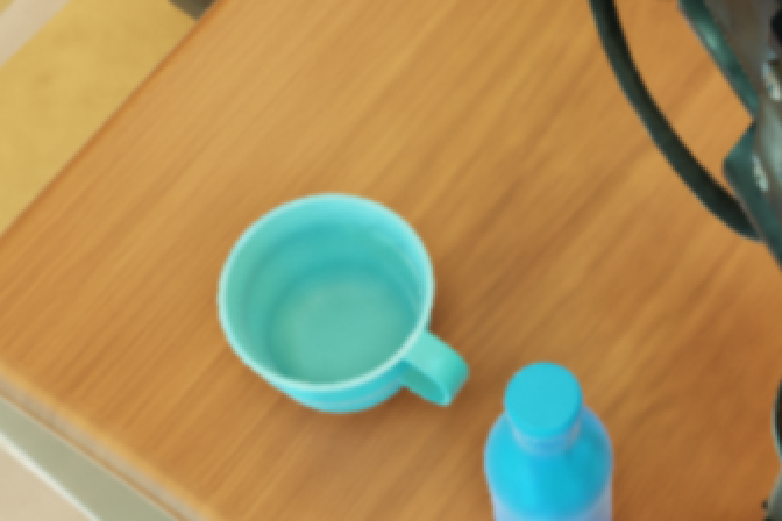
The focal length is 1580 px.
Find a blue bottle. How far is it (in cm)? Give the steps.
Location: (555, 470)
Edges: (484, 468), (611, 468)
Apparent span = 611 − 484 = 127 px
Physical span ≈ 3.1 cm
Depth = focal length × physical span / apparent span = 1580 × 3.1 / 127 = 38.6 cm
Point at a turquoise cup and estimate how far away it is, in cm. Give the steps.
Location: (322, 266)
Edges: (293, 200), (366, 409)
Apparent span = √((366 − 293)² + (409 − 200)²) = 221 px
Physical span ≈ 6.2 cm
Depth = focal length × physical span / apparent span = 1580 × 6.2 / 221 = 44.3 cm
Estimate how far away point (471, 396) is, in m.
0.46
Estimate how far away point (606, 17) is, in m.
0.28
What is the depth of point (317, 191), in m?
0.49
